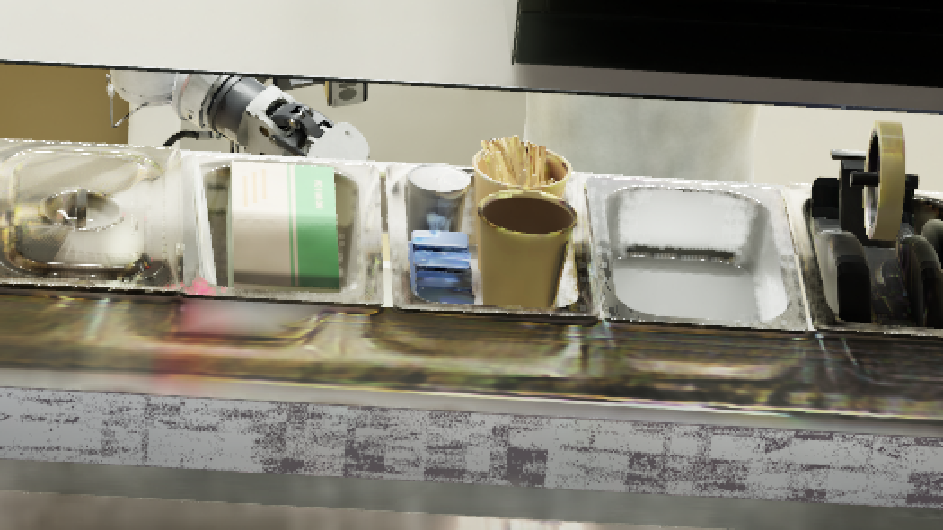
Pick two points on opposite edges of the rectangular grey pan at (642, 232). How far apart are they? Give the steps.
True span ≈ 16.8 cm
Edges: (593, 248), (795, 261)
Span in the image = sqrt((795 - 593)^2 + (261 - 248)^2) = 202 px
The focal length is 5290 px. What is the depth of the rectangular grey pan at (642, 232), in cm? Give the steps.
Distance = focal length * true span / span in the image = 5290 * 16.8 / 202 = 440.0 cm
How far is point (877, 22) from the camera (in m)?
3.988
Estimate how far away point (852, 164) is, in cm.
449.0
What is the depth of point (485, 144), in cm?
444.5
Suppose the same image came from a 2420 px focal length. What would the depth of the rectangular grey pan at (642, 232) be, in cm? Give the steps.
Distance = focal length * true span / span in the image = 2420 * 16.8 / 202 = 201.3 cm
